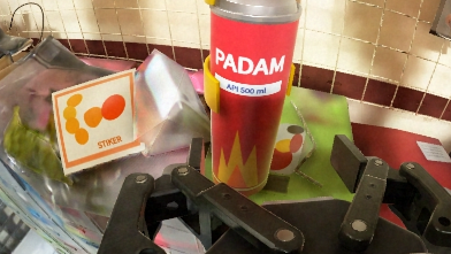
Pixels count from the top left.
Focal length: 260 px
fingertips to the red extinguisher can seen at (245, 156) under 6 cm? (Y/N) Y.
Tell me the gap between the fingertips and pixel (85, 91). Approx. 25.7 cm.
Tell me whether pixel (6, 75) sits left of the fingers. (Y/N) Y.
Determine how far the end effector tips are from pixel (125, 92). Approx. 21.3 cm.
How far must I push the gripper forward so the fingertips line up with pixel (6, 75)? Approx. 17.4 cm.
